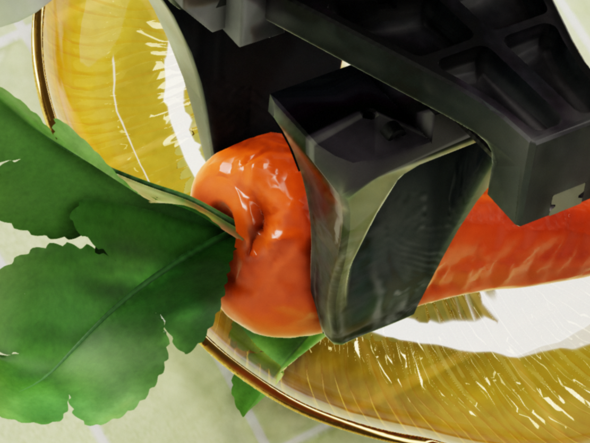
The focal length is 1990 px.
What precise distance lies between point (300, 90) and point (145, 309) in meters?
0.062

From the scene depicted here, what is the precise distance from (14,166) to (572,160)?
0.119m

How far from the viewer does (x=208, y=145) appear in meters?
0.425

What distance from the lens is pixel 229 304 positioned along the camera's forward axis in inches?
16.09

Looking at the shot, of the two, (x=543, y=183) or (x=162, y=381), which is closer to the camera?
(x=543, y=183)

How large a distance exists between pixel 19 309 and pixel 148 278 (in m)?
0.028

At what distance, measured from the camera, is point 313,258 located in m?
0.397

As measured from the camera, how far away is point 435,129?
35.3cm

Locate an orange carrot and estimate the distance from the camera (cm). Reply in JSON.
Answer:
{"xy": [264, 219], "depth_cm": 40.6}

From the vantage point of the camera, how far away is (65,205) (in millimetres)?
401

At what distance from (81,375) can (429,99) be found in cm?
9.5

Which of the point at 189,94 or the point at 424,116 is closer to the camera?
the point at 424,116

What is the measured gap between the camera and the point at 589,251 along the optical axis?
46.2 cm

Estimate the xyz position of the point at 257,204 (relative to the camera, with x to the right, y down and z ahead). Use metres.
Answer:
(-0.008, -0.003, 0.406)

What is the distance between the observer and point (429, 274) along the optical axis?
0.413m

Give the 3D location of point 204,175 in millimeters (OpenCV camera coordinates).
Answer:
(-19, -10, 415)

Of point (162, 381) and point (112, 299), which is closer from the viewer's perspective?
point (112, 299)

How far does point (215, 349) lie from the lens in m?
0.508
